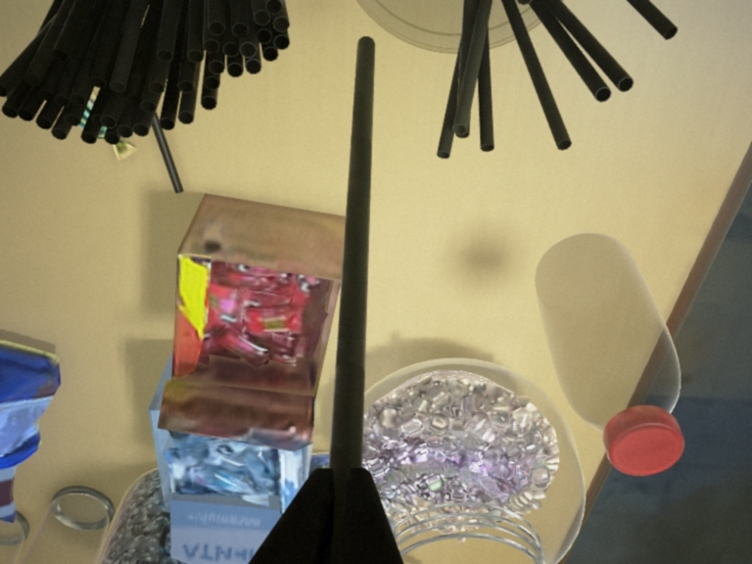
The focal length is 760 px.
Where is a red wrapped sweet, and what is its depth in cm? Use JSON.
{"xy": [224, 335], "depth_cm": 51.6}
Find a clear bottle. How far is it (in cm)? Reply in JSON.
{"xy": [582, 305], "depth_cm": 45.8}
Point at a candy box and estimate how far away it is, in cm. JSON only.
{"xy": [224, 396], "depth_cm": 50.3}
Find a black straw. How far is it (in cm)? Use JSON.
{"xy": [360, 161], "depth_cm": 19.7}
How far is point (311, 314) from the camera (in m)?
0.51
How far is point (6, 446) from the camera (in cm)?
58.1
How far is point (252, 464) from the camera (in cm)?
56.6
